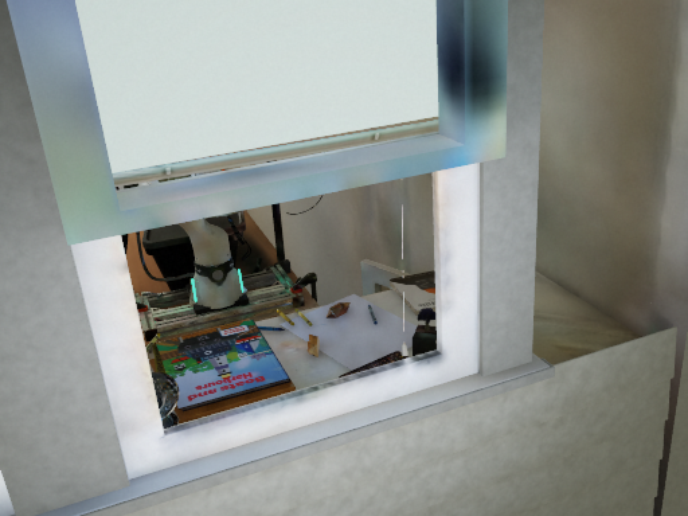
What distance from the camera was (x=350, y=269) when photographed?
10.371ft

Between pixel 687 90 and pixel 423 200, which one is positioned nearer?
pixel 687 90

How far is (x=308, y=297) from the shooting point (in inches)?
93.67

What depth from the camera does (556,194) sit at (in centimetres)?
165.8

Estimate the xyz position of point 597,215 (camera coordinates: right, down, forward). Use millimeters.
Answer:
(542, -91, 1542)

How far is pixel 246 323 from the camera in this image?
1.522 metres

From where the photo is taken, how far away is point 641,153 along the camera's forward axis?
54.46 inches

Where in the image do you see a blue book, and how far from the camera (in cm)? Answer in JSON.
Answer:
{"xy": [204, 370], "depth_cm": 136.2}

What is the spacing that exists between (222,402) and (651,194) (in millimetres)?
895

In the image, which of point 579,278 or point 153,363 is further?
point 579,278

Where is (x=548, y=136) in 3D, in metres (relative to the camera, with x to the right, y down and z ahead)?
(0.467, -0.277, 1.642)

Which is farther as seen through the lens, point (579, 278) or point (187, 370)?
point (579, 278)

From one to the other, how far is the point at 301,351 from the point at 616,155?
0.757 m

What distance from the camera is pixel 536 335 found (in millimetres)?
1520

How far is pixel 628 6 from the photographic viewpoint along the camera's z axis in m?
1.338

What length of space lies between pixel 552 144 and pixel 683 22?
0.443 metres

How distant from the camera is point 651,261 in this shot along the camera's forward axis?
1.419 metres

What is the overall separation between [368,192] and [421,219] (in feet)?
1.442
